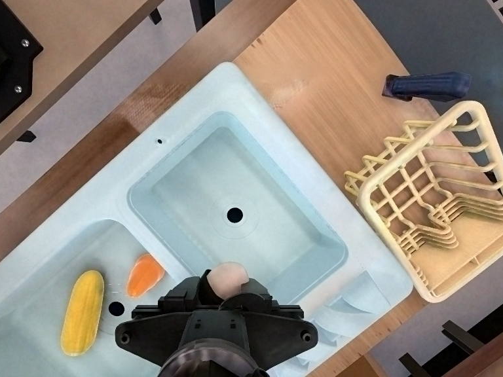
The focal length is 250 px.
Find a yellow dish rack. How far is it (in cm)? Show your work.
Pixel: (429, 262)
Opposite edges: (404, 134), (494, 261)
Size in pixels = √((494 - 404)² + (261 - 134)²) = 156 px
Physical size ≈ 16.8 cm
Depth = focal length × physical size / size in pixels = 250 × 16.8 / 156 = 26.9 cm
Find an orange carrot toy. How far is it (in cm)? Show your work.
Pixel: (145, 279)
Opposite edges: (133, 268), (152, 287)
Size in pixels = √((152 - 133)² + (287 - 268)²) = 27 px
Physical size ≈ 2.6 cm
Depth = focal length × physical size / size in pixels = 250 × 2.6 / 27 = 24.1 cm
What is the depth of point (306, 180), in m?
0.21
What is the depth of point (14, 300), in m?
0.24
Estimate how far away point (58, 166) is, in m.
0.30
